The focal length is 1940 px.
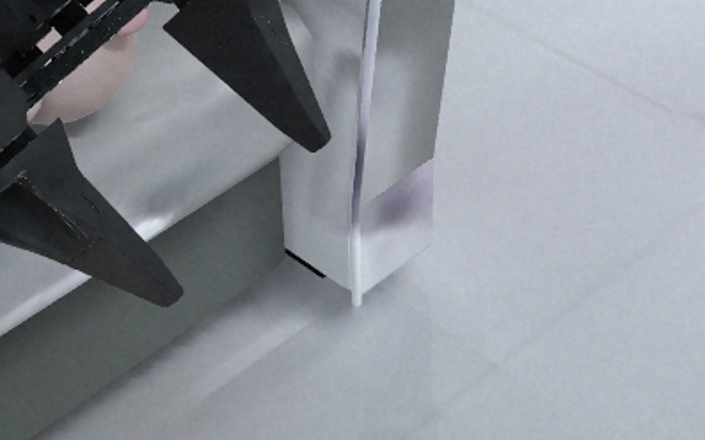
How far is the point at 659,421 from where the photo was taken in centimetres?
154.4

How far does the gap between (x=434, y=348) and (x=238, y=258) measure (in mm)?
180

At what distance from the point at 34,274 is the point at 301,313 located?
15.36 inches

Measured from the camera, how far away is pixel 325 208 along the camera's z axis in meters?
1.566

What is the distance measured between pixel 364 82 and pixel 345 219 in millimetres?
160

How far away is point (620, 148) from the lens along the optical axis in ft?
5.876

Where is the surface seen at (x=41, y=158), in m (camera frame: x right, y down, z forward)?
(-0.095, -0.019, 0.589)

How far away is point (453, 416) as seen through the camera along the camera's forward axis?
1552 millimetres

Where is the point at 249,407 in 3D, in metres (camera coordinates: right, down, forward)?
(-0.083, 0.151, 1.563)

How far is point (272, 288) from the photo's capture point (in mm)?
1664

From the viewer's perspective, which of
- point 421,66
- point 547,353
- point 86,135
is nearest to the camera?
point 86,135

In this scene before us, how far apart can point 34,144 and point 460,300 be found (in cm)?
108.4

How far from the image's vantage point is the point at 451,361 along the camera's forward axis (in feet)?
5.238

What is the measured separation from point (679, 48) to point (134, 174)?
2.489 feet

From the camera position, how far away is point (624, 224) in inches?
67.50

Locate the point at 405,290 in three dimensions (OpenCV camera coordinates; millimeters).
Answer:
(45, 60, 1659)

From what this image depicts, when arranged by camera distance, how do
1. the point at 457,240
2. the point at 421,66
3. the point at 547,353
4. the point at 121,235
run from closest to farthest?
the point at 121,235 < the point at 421,66 < the point at 547,353 < the point at 457,240

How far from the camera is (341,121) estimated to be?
148.4 centimetres

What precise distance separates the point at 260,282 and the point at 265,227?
0.338 ft

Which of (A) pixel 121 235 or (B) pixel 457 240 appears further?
(B) pixel 457 240

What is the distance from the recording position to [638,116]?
1.825 m

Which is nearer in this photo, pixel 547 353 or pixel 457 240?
pixel 547 353
